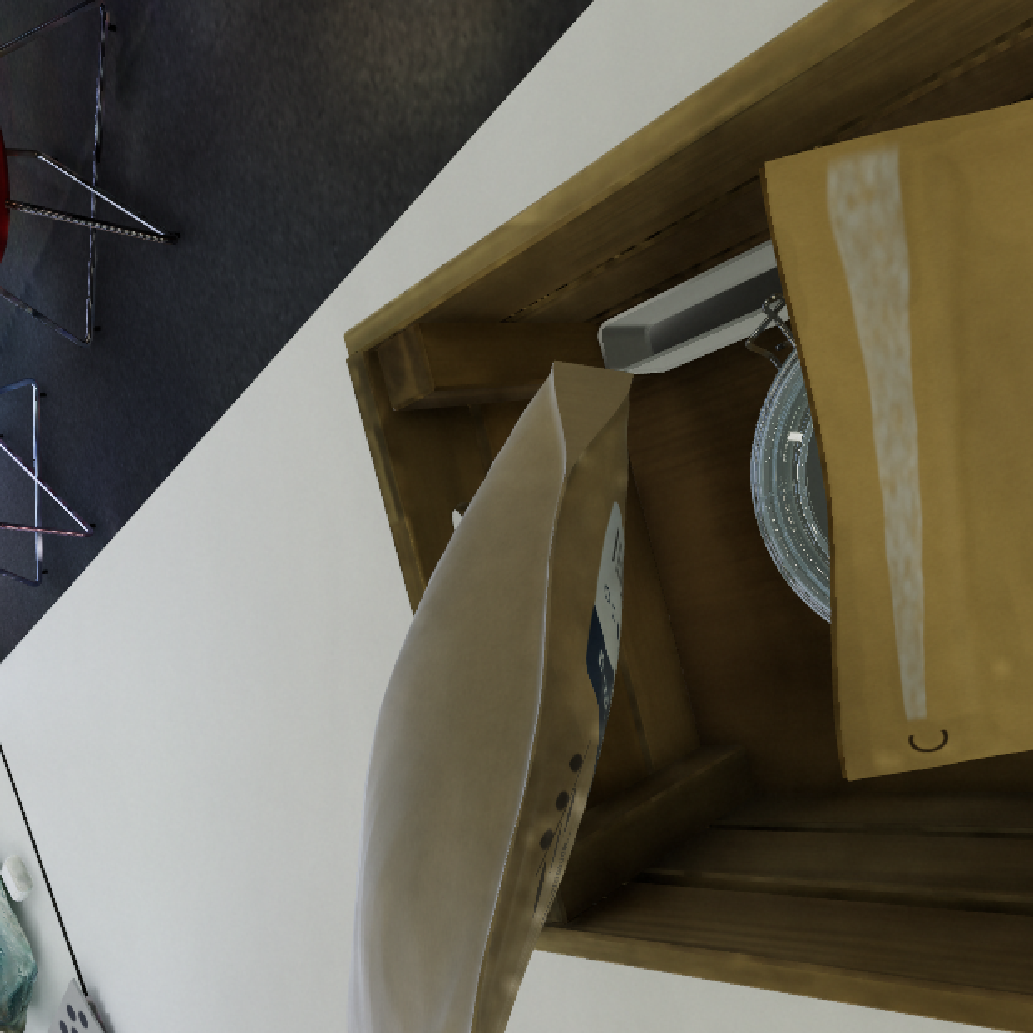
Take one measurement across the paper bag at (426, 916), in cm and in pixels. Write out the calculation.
True size ~ 3.2 cm
Opposite edges: (356, 899), (535, 944)
Apparent size = sqrt((535 - 356)**2 + (944 - 899)**2) = 185 px
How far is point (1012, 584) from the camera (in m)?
0.183
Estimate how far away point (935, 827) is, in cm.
29.6
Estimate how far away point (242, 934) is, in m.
0.788
